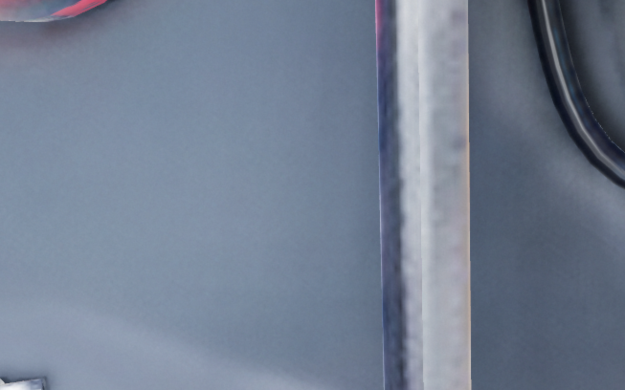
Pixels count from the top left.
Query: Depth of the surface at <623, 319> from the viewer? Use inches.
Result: About 6.6 in
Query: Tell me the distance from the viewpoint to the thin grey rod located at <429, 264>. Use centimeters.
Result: About 8.6 cm
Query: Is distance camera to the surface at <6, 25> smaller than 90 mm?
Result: No
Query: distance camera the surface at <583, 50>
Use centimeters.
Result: About 16.3 cm
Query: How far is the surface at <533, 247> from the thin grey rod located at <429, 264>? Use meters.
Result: About 0.085 m
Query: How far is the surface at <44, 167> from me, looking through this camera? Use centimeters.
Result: About 17.7 cm
